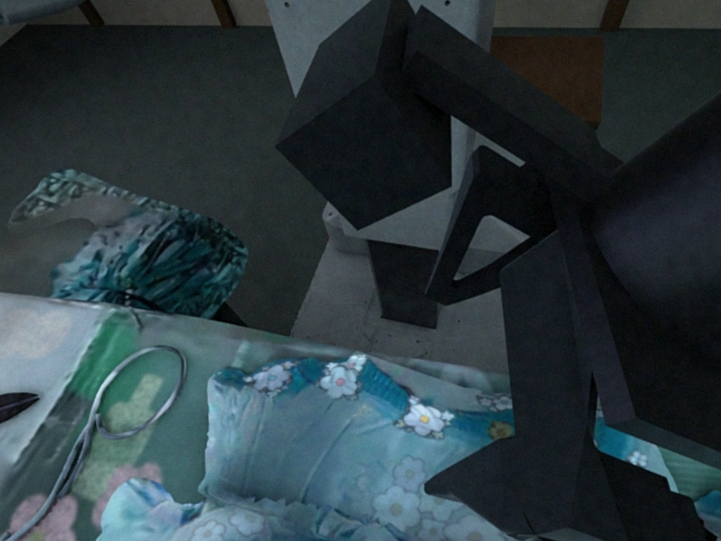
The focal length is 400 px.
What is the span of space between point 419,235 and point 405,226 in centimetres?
2.4

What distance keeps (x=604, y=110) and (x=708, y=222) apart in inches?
67.22

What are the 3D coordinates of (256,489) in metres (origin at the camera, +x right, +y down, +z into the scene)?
(-0.056, 0.118, 0.212)

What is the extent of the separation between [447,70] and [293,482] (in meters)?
0.211

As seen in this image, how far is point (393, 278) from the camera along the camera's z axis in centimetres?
72.2

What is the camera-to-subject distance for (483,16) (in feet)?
1.122

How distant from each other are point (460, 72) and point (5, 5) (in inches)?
14.12

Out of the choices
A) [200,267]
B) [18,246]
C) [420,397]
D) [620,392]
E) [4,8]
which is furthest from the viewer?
[18,246]

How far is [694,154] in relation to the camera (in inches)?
3.29

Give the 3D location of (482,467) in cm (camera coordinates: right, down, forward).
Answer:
(3.1, 5.0, 10.0)

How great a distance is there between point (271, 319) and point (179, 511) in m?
1.098

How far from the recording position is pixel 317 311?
0.915 metres

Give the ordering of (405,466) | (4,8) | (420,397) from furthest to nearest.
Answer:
(4,8) > (420,397) > (405,466)

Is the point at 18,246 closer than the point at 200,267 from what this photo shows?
No

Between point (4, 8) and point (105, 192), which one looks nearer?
point (4, 8)

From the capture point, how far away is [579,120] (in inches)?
3.61

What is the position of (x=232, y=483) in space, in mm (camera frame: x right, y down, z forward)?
(-70, 116, 214)

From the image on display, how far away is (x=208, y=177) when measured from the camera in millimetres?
1606

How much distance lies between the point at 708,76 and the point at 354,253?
1.525 meters

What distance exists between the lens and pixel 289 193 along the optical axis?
149.1 centimetres

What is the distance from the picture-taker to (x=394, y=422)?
0.221m

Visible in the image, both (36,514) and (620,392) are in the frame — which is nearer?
(620,392)

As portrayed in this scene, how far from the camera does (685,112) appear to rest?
4.621ft
